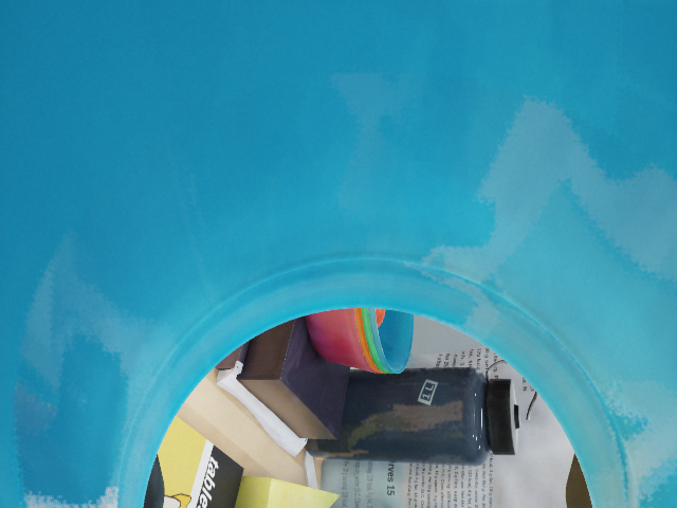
A string stretched from point (571, 235) to point (389, 33) would measure 0.03m.
Seen from the camera, of point (135, 18) and point (434, 269) the further one is point (434, 269).
As for point (239, 395) and point (577, 269), the farther away is point (239, 395).
